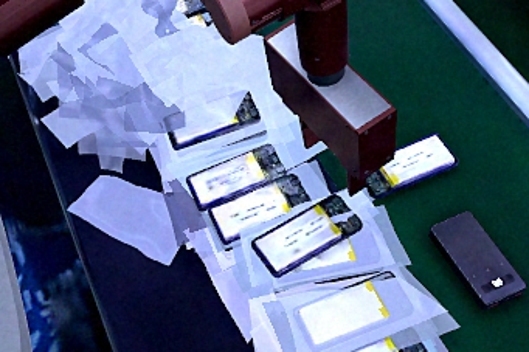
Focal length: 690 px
I'm wondering whether the translucent white packaging near <311, 317> is less wide than 6 cm.
A. Yes B. No
B
From the image, estimate how long the translucent white packaging near <311, 317> really is.
A. 17 cm B. 29 cm
A
In the real world, how long is the open power bank near <272, 247>?
A. 33 cm B. 14 cm C. 22 cm D. 52 cm
B
Check whether the open power bank near <272, 247> measures more than 5 cm from side to side.
A. No B. Yes
B
Depth to the open power bank near <272, 247>, please.
A. 169 cm B. 92 cm
B
what depth is the translucent white packaging near <311, 317> at
A. 88 cm B. 47 cm C. 13 cm D. 25 cm
A
